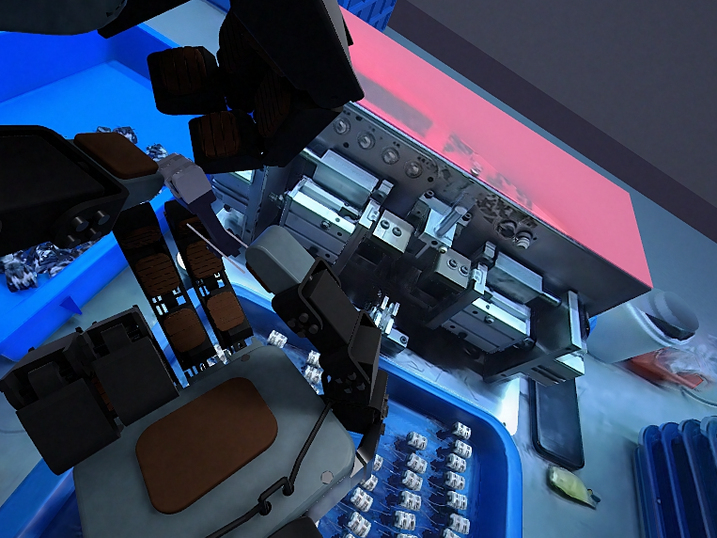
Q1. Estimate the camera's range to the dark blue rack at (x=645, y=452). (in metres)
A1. 0.483 metres

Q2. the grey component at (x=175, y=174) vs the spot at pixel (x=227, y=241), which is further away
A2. the spot at pixel (x=227, y=241)

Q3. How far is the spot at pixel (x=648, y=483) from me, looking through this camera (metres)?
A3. 0.459 metres

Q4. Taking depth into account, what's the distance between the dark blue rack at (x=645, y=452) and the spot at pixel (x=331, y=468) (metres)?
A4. 0.554 metres

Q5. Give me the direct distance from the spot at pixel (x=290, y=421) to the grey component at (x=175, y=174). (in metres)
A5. 0.125 metres

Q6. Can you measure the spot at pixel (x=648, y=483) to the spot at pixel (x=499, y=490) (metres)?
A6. 0.270 metres

